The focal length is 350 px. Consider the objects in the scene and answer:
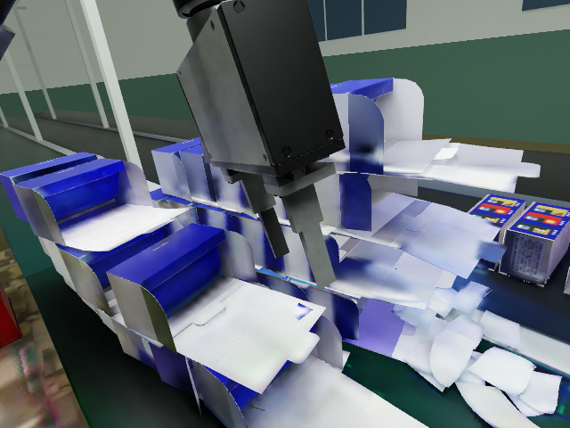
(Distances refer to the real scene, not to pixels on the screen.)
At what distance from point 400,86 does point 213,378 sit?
1.184 ft

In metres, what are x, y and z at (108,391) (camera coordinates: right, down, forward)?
(-0.205, 0.206, 0.407)

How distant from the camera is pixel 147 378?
0.418 metres

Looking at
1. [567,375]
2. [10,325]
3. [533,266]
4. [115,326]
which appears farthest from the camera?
[10,325]

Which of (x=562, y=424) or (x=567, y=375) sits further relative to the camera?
(x=567, y=375)

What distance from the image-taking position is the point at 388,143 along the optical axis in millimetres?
414

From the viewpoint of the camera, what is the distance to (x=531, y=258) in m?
0.494

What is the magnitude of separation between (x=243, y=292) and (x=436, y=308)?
252mm

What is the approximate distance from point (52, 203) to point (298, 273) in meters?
0.337

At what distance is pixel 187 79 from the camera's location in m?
0.264

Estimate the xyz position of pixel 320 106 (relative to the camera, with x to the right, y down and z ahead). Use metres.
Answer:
(0.018, -0.056, 0.182)

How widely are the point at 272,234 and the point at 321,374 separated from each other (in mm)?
191

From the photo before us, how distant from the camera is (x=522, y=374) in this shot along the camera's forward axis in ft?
1.172

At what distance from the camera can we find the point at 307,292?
43.9 cm

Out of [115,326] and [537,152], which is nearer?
[115,326]

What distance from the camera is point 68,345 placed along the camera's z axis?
48.6 centimetres

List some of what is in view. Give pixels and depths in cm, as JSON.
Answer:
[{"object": "empty blue box", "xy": [72, 196], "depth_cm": 48.3}, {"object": "wide paper slip", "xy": [505, 371], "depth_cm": 36.3}, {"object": "printed box", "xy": [549, 244], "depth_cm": 47.2}]

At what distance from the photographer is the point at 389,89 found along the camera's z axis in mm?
391
